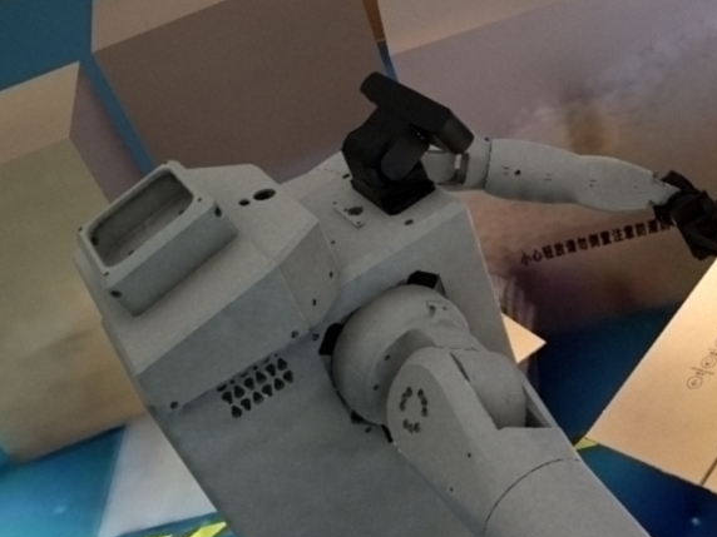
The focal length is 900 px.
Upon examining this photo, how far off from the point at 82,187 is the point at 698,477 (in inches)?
63.66

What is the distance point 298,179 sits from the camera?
4.197ft

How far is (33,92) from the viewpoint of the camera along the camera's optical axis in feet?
8.038

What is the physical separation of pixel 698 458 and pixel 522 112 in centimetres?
99.9

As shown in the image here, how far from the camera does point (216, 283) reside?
0.832 metres

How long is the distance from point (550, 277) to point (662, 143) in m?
0.442

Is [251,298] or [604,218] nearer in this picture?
[251,298]

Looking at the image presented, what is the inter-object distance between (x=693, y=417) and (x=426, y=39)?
0.979m

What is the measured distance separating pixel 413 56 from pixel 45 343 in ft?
4.168

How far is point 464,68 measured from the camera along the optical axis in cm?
183.4

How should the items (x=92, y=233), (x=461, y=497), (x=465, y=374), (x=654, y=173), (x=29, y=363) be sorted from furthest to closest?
1. (x=29, y=363)
2. (x=654, y=173)
3. (x=92, y=233)
4. (x=465, y=374)
5. (x=461, y=497)

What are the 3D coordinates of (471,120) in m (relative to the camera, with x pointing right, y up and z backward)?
(0.245, 0.319, -1.918)

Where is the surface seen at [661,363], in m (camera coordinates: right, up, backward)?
(0.428, -0.135, -1.249)

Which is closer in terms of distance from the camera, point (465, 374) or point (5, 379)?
point (465, 374)

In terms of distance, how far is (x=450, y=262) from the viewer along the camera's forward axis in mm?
970

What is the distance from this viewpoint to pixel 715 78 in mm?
1874

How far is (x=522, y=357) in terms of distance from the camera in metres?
1.980

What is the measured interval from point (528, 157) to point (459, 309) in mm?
570

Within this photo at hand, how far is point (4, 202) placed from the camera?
2183mm

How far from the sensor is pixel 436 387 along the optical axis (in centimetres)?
83.1

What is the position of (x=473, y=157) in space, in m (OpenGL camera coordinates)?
(0.194, 0.189, -1.506)

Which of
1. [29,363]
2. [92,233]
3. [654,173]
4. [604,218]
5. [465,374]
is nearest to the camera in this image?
[465,374]

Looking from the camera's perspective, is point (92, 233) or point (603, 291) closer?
point (92, 233)
